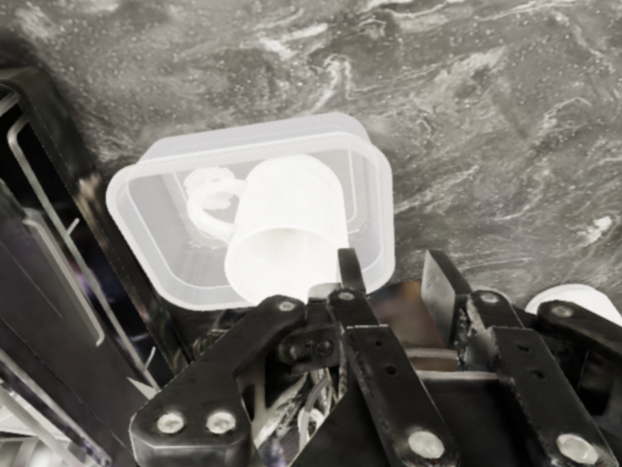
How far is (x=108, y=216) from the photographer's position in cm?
32.3

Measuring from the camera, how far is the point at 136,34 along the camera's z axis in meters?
0.25

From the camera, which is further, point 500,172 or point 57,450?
point 500,172

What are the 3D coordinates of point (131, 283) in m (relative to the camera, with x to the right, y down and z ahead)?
(-0.153, 0.043, 0.346)

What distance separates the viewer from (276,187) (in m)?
0.26

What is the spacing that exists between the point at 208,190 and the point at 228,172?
0.04m

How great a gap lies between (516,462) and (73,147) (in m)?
0.31

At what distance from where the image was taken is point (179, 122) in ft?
0.95

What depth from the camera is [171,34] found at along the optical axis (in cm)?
25.2

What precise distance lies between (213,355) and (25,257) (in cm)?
21.8

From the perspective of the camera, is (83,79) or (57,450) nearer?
(57,450)

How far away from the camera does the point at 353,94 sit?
0.909ft

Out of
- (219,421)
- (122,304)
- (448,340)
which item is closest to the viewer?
(219,421)

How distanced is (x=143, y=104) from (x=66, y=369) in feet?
0.63

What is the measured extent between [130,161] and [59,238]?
10.3cm

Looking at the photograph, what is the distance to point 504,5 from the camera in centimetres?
24.2

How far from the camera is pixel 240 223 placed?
0.822 feet

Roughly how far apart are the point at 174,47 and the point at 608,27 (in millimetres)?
264

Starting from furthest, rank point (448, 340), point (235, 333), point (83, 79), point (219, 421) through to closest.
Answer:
1. point (83, 79)
2. point (448, 340)
3. point (235, 333)
4. point (219, 421)

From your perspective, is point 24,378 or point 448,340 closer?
point 448,340

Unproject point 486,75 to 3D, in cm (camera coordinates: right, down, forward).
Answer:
(11.3, -10.2, 26.9)

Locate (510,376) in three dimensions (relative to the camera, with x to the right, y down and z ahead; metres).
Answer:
(0.042, 0.030, 0.088)

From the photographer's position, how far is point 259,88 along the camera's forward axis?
274mm
